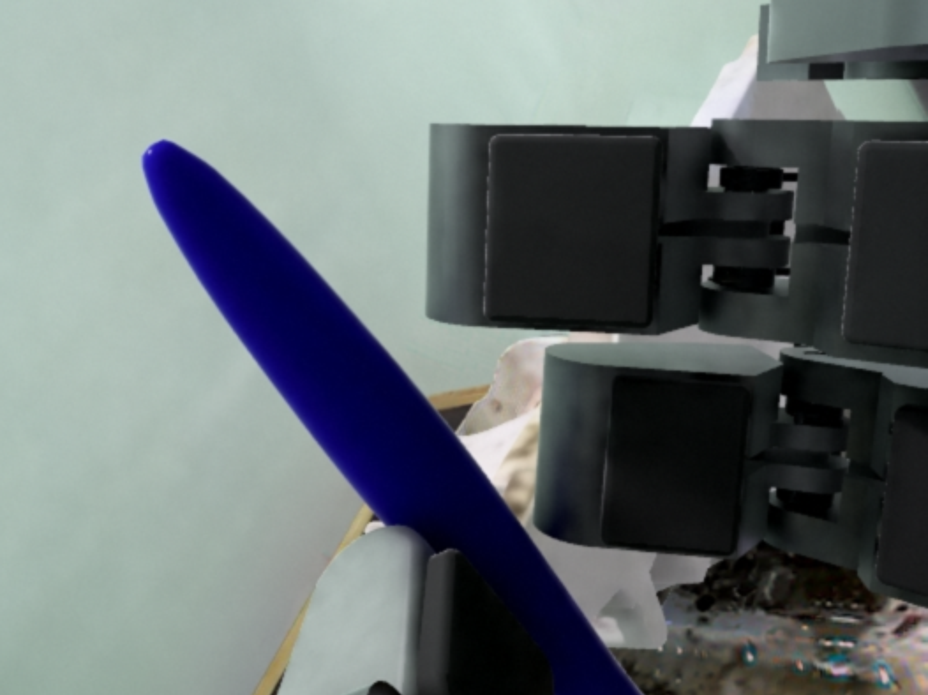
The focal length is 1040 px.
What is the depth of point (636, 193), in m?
0.110
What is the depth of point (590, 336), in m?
0.353
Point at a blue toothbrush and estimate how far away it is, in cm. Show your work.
Position in the image: (223, 251)
Edges: (342, 476), (431, 404)
Size in pixels = sqrt((431 - 342)^2 + (476 - 404)^2) = 114 px
Physical size ≈ 1.3 cm
Distance = focal length * physical size / size in pixels = 1040 * 1.3 / 114 = 11.9 cm
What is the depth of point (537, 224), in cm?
11.2
